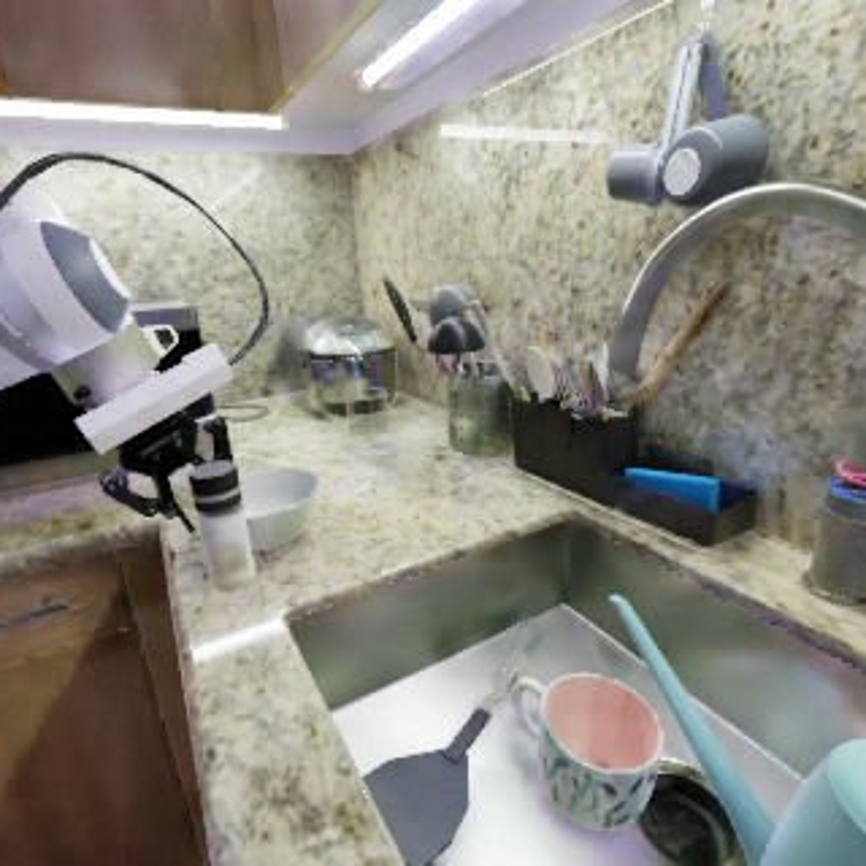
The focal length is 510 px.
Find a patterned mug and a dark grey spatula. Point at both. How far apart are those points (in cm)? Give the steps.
Patterned mug: pixel (588, 726), depth ~ 49.5 cm
Dark grey spatula: pixel (399, 786), depth ~ 46.9 cm
Gap across the image ~ 18.9 cm
Depth gap = 49.5 - 46.9 = 2.6 cm
Total distance = sqrt(gap across the image**2 + depth gap**2) = sqrt(18.9**2 + 2.6**2) = 19.1 cm
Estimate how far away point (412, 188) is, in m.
1.057
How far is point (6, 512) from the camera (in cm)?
75.9
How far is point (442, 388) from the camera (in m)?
1.120
